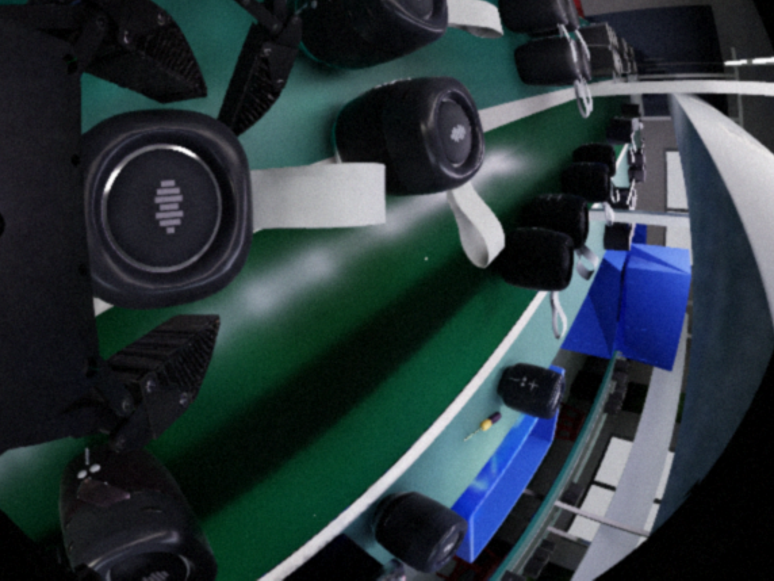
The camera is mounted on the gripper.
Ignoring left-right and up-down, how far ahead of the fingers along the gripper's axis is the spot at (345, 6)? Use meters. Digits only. 0.108
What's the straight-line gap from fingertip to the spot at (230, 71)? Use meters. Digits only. 0.196
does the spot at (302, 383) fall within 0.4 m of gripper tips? Yes
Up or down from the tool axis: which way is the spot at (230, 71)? up
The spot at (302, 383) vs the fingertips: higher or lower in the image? Lower
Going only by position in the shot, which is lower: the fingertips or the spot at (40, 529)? The spot at (40, 529)
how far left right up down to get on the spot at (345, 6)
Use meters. 0.066 to the right, 0.172 up
